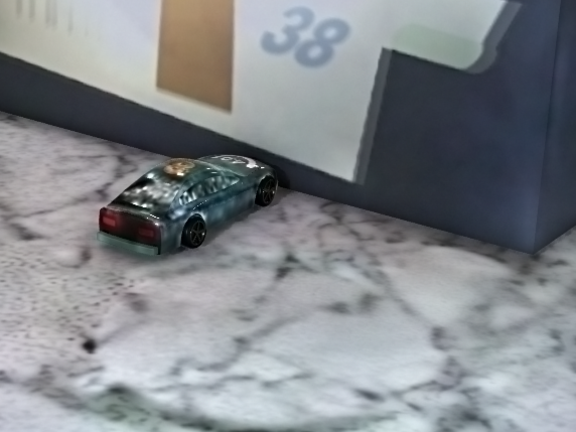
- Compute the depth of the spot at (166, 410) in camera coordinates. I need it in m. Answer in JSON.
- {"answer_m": 0.446}
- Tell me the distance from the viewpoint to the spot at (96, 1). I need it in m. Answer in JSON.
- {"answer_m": 0.607}
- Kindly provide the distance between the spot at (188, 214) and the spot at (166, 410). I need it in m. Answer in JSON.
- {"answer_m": 0.103}
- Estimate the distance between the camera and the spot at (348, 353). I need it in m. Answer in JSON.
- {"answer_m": 0.480}
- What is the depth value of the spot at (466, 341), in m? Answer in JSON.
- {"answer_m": 0.489}
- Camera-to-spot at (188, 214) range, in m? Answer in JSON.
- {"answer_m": 0.536}
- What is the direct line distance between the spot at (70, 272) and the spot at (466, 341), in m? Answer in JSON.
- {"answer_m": 0.118}
